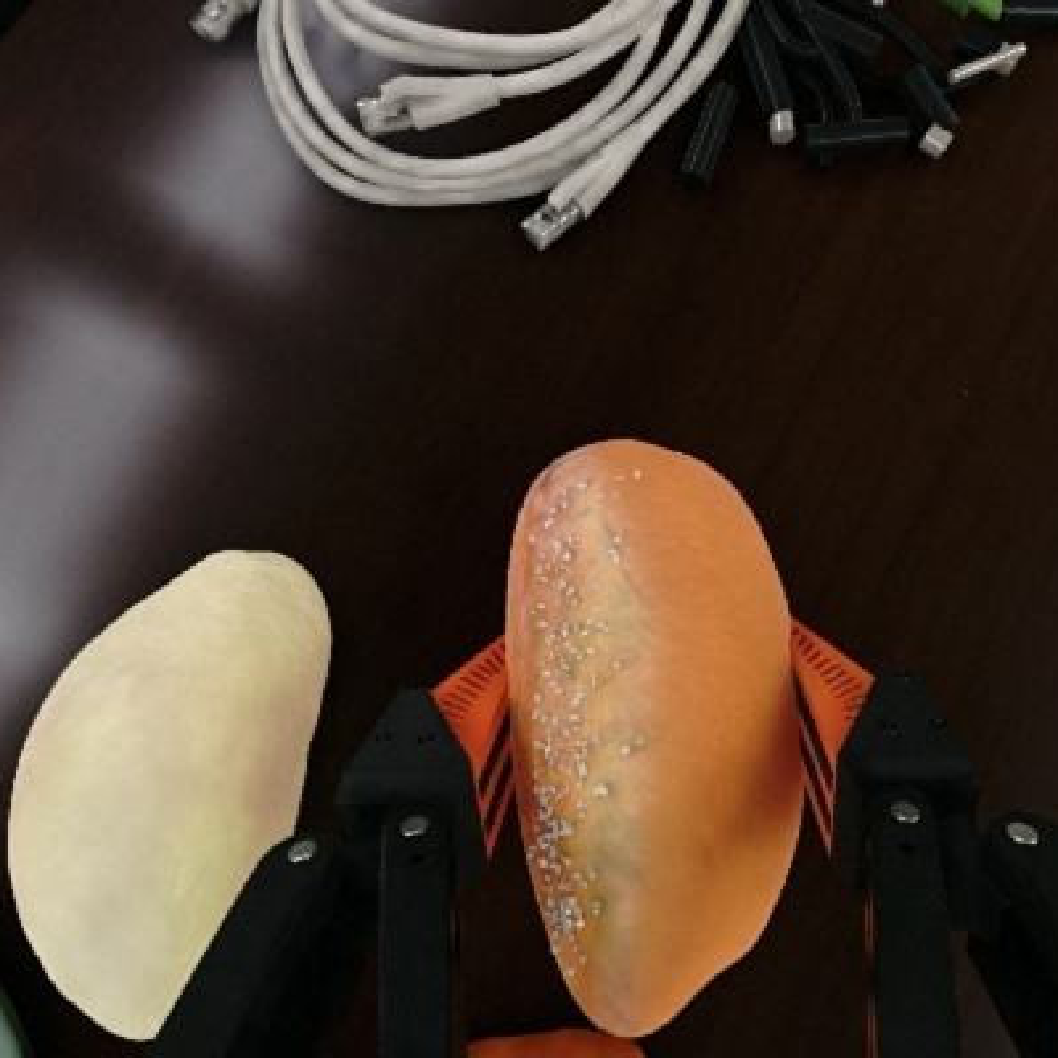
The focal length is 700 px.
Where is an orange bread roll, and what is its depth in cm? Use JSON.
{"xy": [604, 546], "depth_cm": 16.2}
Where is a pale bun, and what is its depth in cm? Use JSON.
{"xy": [138, 800], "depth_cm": 16.9}
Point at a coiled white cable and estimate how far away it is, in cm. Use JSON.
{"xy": [583, 183], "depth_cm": 25.2}
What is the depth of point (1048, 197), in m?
0.268
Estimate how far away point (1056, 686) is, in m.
0.226
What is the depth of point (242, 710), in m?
0.180
